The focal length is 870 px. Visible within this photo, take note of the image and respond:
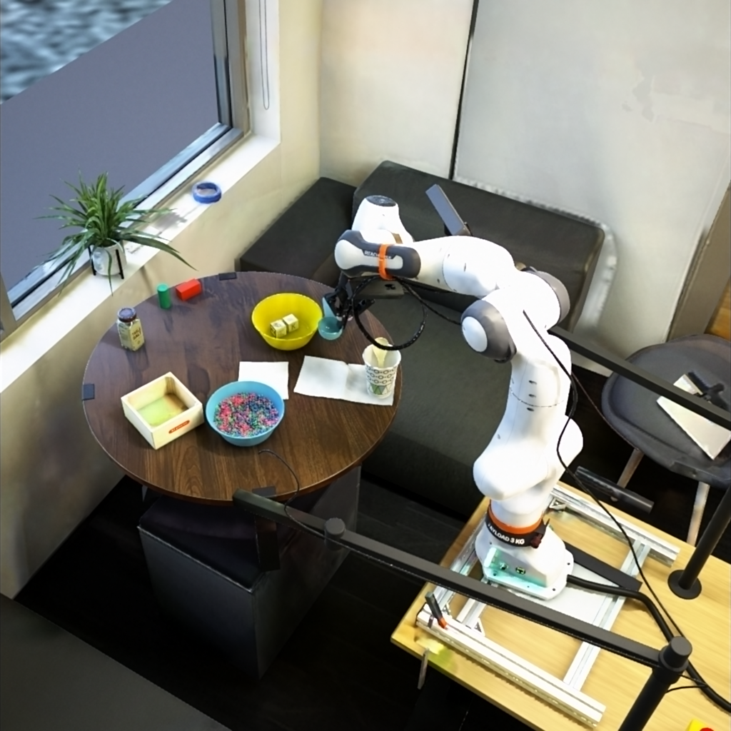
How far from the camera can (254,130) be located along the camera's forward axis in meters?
3.286

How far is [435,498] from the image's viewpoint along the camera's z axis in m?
3.072

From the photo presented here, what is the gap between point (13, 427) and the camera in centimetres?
245.0

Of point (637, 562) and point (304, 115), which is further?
point (304, 115)

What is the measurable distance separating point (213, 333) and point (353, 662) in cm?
117.1

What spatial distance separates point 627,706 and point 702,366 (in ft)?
5.135

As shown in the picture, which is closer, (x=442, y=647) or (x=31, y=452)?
(x=442, y=647)

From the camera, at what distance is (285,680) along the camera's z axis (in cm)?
267.0

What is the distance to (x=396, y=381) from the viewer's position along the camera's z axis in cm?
214.2

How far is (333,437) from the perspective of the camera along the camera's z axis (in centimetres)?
200.8

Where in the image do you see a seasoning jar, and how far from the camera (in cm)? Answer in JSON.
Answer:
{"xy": [131, 335], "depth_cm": 214.2}

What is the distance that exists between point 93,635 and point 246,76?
77.29 inches

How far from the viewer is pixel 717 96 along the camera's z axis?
2.717 meters

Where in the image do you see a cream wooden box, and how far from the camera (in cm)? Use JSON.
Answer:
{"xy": [176, 414], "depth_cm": 203.3}

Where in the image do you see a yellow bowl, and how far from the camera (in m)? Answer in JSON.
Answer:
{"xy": [269, 310], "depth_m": 2.249}

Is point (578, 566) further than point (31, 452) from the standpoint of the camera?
No

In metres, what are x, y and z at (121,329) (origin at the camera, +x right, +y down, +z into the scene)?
(-0.599, -0.088, 2.142)

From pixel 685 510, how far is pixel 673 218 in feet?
3.469

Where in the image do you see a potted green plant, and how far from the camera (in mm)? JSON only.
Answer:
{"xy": [107, 252], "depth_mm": 2515}

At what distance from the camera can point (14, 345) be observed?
8.085 ft

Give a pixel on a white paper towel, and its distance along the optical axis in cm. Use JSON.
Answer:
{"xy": [322, 377], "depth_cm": 213.4}

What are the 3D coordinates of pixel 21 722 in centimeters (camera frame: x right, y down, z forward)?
(-85.1, 88.3, 216.2)
